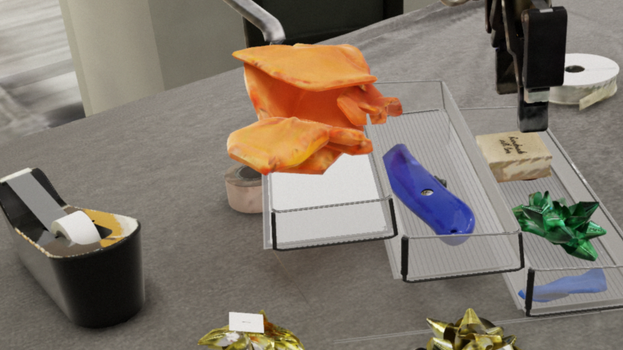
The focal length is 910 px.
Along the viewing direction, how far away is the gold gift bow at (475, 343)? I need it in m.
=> Around 0.513 metres.
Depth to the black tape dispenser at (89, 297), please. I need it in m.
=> Around 0.600 metres.
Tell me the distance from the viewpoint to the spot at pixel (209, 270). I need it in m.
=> Around 0.671 metres.
